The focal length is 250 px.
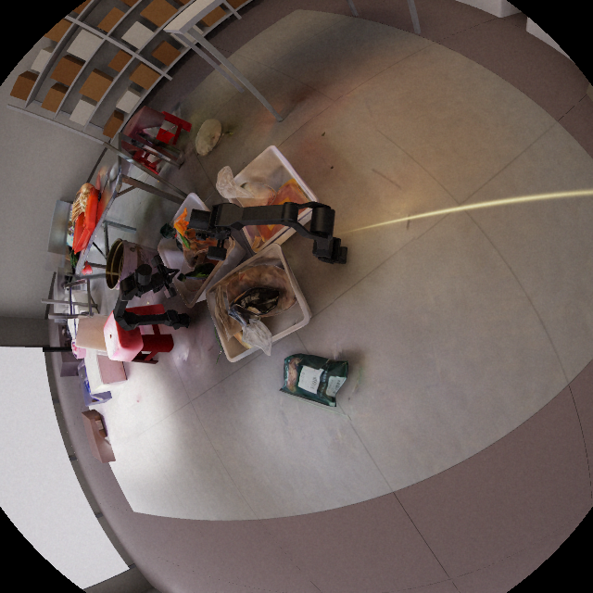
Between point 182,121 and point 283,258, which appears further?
point 182,121

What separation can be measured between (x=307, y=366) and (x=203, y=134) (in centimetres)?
154.4

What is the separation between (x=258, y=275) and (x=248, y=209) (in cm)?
39.9

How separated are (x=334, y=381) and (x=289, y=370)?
19.3 centimetres

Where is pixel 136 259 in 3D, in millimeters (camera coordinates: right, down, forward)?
(-903, -207, 1206)

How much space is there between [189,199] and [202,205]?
0.15 m

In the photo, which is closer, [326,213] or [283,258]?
[326,213]

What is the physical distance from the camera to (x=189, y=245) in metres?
1.09

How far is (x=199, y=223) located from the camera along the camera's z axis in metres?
0.64

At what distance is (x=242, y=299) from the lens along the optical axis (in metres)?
0.92

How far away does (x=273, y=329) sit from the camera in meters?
1.02

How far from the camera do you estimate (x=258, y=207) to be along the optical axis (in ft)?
1.86

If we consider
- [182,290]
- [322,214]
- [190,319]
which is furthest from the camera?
[190,319]

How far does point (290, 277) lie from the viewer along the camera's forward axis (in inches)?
34.40

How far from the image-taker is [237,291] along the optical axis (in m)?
0.98

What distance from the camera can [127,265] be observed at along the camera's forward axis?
115.2 cm

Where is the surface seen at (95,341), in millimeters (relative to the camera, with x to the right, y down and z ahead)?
(-1492, 334, 1424)
